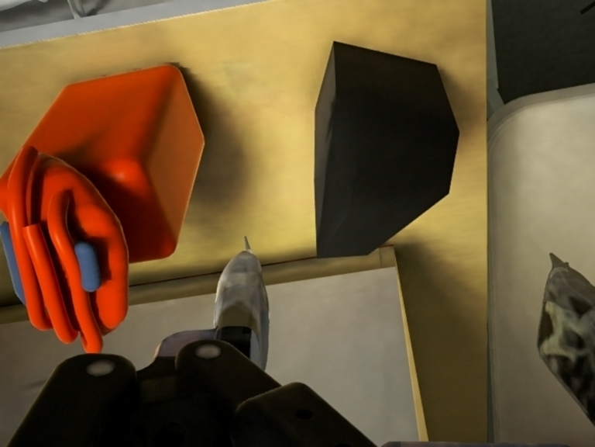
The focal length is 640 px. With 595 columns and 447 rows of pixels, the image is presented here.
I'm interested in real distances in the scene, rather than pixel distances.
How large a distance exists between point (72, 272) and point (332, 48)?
182 millimetres

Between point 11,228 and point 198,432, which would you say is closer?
point 198,432

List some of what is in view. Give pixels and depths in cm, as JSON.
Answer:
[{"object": "black angular block", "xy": [392, 124], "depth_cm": 28.6}]

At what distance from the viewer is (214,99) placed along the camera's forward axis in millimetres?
366

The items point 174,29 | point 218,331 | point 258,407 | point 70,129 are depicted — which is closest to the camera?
point 258,407

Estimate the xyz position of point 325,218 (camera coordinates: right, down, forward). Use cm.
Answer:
(1.2, -0.2, 26.7)

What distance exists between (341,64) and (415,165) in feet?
0.245

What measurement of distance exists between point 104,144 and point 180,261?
0.553 ft

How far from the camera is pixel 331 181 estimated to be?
272 millimetres

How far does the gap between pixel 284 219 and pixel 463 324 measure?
0.163 meters

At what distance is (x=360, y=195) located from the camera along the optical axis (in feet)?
0.874

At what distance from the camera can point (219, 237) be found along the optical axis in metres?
0.429

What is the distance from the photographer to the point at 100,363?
0.112m

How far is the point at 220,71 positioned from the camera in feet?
1.166

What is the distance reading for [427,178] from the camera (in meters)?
0.279

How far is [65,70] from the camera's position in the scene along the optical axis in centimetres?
35.7

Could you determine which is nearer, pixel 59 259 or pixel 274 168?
pixel 59 259

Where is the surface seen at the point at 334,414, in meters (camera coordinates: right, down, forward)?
(0.005, 0.028, 0.094)
